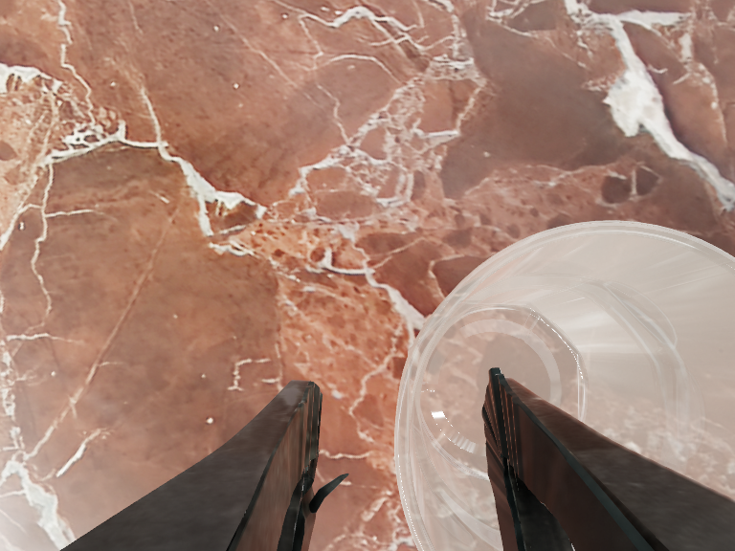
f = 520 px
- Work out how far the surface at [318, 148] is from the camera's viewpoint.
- roughly 19.1 centimeters
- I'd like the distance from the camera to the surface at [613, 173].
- roughly 19.3 centimeters
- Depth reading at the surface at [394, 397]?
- roughly 18.3 centimeters
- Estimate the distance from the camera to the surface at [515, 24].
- roughly 19.7 centimeters
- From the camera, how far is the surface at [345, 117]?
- roughly 19.2 centimeters
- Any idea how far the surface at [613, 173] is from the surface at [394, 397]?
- roughly 11.6 centimeters
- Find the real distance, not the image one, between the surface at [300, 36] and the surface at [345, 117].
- roughly 3.5 centimeters
